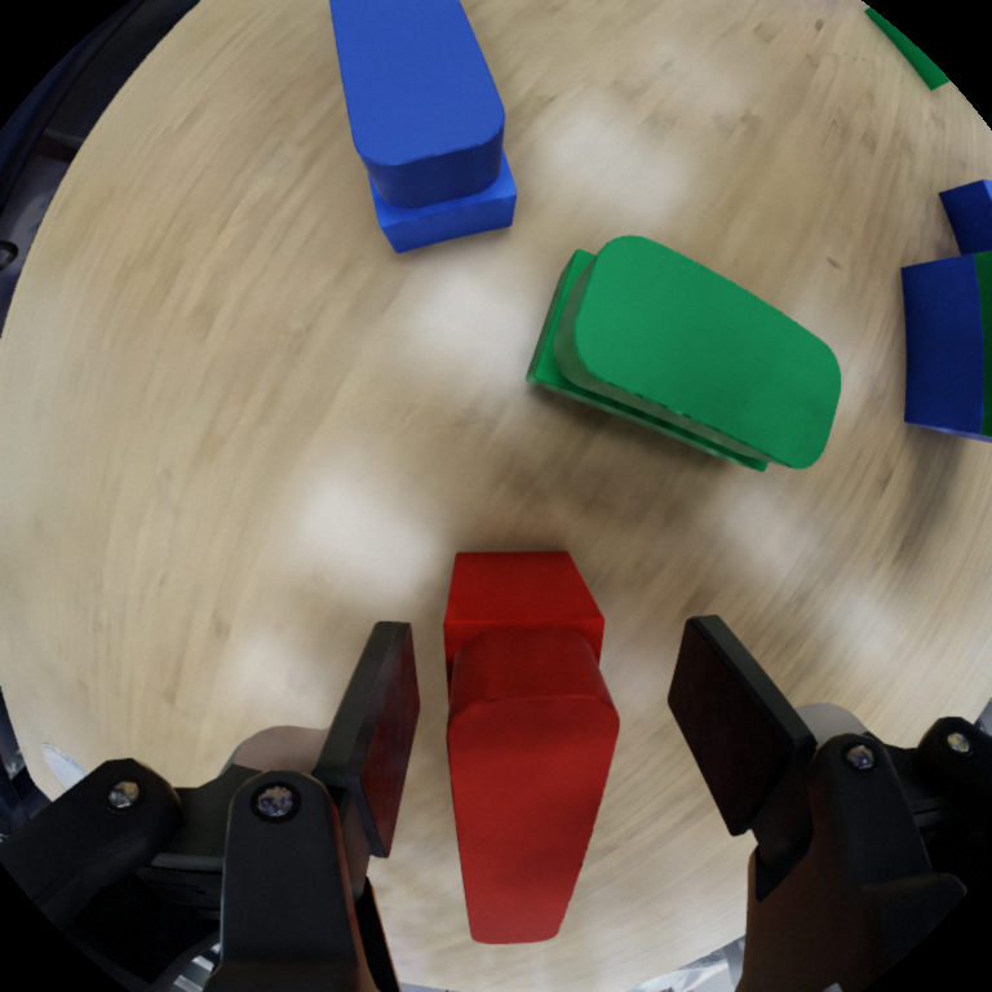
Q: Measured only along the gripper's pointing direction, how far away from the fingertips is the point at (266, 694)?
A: 0.036 meters
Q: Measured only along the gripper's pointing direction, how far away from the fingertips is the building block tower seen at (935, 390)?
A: 0.026 meters
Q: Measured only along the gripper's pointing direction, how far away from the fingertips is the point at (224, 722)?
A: 0.035 meters
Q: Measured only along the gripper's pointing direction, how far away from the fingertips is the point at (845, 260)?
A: 0.041 meters
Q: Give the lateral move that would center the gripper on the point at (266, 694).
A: 0.092 meters left
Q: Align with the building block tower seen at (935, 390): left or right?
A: Right
